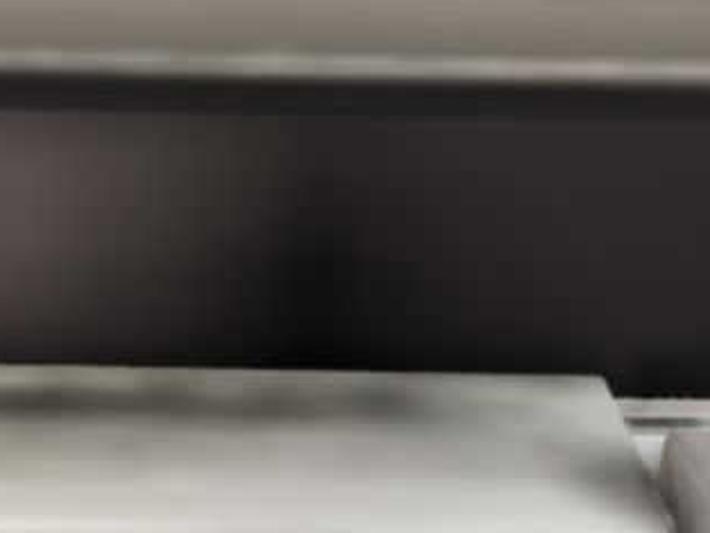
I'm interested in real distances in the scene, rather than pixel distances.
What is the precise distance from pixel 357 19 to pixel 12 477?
0.048 metres

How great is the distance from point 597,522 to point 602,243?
0.022 meters

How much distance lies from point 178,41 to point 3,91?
1.4 centimetres

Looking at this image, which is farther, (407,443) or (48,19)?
(48,19)

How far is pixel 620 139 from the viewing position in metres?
0.104

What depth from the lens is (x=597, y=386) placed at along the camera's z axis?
0.347 feet

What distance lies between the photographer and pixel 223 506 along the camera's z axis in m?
0.089

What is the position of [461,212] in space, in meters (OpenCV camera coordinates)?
(0.006, -0.003, 0.105)

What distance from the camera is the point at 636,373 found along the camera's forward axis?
0.353 feet

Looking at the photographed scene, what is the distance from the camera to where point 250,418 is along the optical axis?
0.099 meters

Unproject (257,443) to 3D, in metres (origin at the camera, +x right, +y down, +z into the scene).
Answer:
(-0.005, 0.010, 0.096)

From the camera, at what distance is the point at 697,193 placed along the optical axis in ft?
0.346

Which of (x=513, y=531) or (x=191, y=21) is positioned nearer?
(x=513, y=531)

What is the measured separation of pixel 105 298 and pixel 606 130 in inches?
1.26

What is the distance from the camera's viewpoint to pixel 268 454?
95 mm

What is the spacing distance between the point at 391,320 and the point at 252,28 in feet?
0.082

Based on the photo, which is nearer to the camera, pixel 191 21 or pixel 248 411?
pixel 248 411

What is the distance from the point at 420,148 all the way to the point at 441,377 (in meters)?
0.014

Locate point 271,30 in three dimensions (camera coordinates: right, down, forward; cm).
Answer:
(-0.6, -1.6, 11.7)

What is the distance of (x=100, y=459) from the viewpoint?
3.67 inches

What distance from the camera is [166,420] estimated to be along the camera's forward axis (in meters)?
0.098
